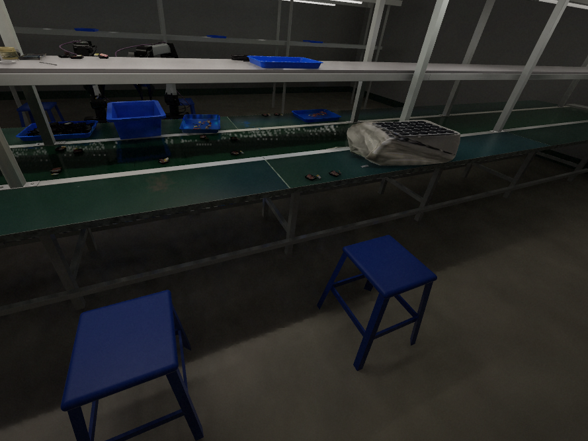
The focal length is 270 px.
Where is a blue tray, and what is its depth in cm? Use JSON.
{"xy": [313, 64], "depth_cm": 127.6}
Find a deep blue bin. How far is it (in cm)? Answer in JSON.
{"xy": [139, 114], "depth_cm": 174.7}
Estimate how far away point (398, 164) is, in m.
1.374
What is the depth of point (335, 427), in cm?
103.9
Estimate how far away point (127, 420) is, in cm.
102.0
